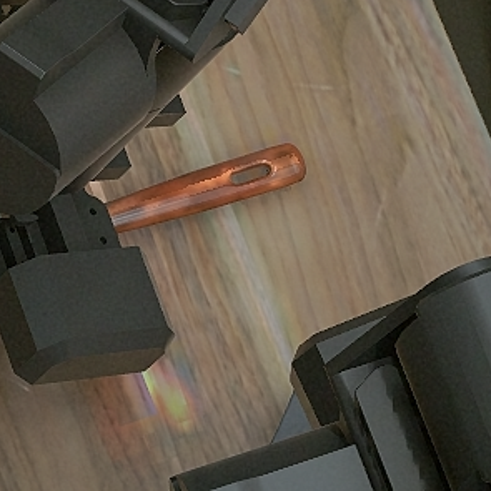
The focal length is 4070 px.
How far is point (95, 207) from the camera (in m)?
1.511
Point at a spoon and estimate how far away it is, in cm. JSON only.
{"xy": [292, 170], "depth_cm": 162.2}
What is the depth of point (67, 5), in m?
1.372
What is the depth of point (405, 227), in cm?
162.1
